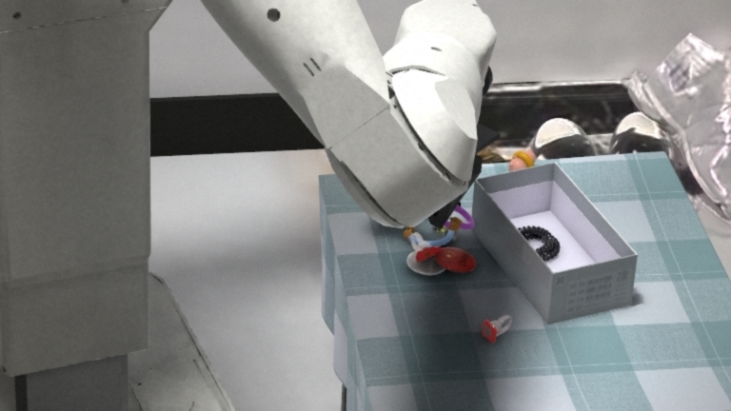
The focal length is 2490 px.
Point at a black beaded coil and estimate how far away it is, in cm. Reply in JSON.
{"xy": [550, 243], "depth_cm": 265.3}
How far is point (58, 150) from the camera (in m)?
2.414
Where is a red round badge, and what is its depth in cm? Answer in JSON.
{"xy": [463, 261], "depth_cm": 263.6}
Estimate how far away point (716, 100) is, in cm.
353.6
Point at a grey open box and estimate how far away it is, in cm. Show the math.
Location: (528, 194)
Opposite edges: (509, 277), (596, 207)
Size in pixels = √((596 − 509)² + (277 − 207)²) = 112 px
Physical size ≈ 11.8 cm
Depth = focal length × physical size / size in pixels = 2490 × 11.8 / 112 = 262.3 cm
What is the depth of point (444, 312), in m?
2.573
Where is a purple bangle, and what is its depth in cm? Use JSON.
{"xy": [454, 223], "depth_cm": 258.2}
